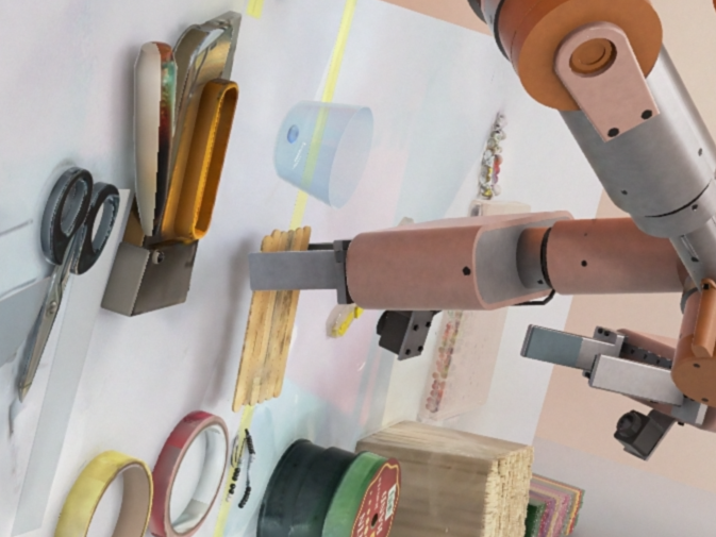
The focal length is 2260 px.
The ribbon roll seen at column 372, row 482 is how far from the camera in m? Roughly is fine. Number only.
1.6
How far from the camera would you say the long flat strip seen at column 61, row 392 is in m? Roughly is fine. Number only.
1.2
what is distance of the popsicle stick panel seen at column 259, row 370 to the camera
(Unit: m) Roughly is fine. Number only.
1.4
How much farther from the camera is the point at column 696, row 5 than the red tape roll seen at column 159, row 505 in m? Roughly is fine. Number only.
1.9
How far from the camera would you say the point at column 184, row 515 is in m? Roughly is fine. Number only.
1.4
